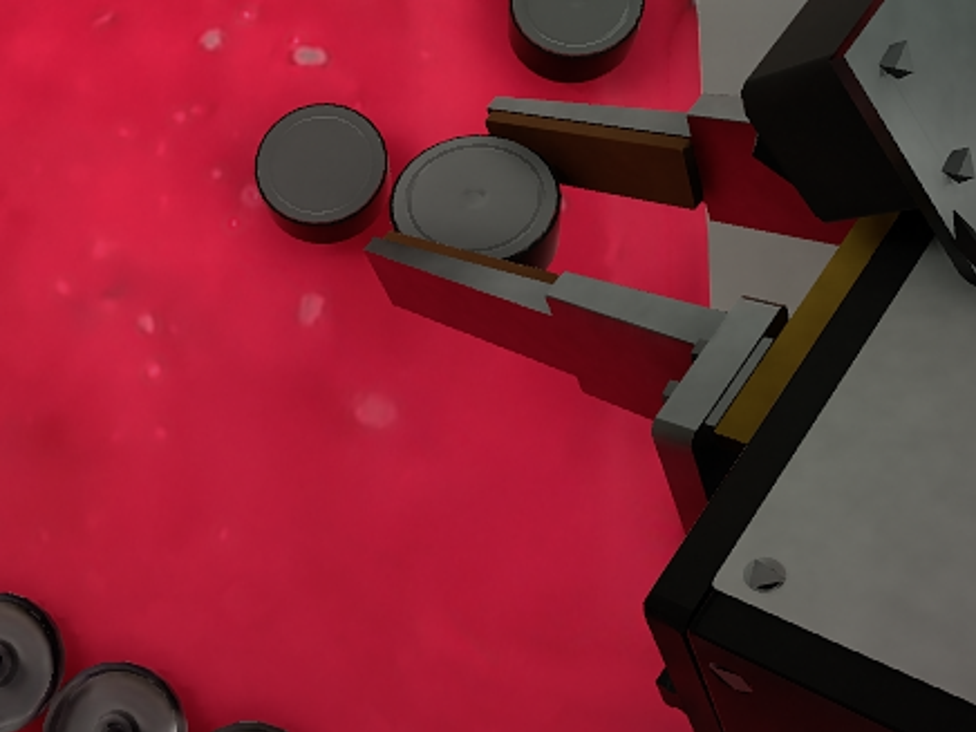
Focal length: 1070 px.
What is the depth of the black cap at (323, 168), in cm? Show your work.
Physical size ≈ 3.7 cm
Edge pixels: (323, 102), (323, 244)
Apparent size = 244 − 102 = 142 px
Depth = focal length × physical size ÷ apparent size = 1070 × 3.7 ÷ 142 = 27.9 cm
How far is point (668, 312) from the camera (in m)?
0.163
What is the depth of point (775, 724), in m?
0.126
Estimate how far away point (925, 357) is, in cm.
13.0
